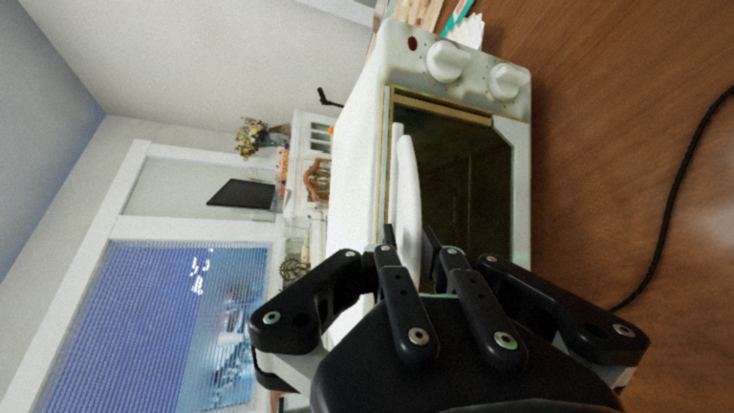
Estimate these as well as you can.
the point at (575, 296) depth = 9 cm
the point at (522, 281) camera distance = 10 cm
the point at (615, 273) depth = 20 cm
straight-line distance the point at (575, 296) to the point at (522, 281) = 2 cm
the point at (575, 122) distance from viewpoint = 23 cm
